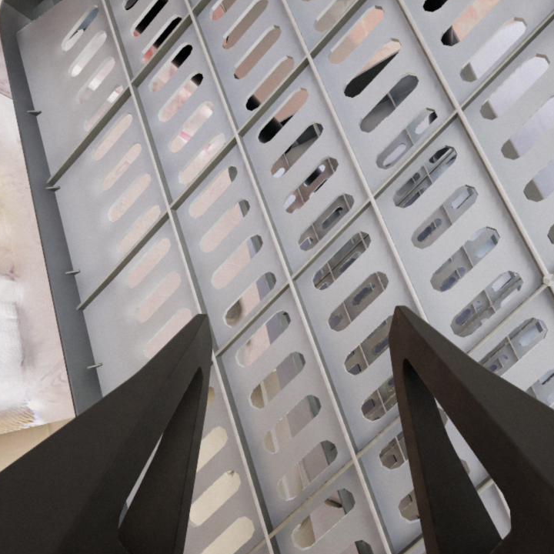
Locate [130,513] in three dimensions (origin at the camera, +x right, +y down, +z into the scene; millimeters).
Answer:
(-33, 54, 91)

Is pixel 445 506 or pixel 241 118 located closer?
pixel 445 506

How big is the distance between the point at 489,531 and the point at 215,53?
0.206 meters

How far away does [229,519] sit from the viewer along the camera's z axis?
156 millimetres

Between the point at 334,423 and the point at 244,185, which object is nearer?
the point at 334,423

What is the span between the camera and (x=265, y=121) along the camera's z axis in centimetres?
17.5

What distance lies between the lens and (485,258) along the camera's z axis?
0.456 feet

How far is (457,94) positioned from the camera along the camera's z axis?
0.490 ft

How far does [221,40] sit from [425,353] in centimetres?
17.5

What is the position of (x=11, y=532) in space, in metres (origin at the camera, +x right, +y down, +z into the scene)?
(-0.031, 0.030, 0.047)

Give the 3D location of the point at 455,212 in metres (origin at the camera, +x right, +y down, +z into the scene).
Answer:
(0.176, -0.063, 0.379)

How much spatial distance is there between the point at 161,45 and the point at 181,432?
0.595 ft

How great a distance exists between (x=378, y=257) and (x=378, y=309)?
20mm

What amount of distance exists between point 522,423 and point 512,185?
4.27 inches

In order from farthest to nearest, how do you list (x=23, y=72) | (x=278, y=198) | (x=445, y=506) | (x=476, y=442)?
(x=23, y=72), (x=278, y=198), (x=445, y=506), (x=476, y=442)

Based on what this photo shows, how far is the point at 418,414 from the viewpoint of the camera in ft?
0.318

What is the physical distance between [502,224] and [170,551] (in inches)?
5.56

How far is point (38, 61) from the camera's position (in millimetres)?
225

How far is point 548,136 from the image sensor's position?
0.137 metres

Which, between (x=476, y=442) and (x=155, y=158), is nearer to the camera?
(x=476, y=442)

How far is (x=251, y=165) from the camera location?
172 millimetres

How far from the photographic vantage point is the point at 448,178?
147 millimetres

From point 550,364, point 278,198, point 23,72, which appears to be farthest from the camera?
point 23,72
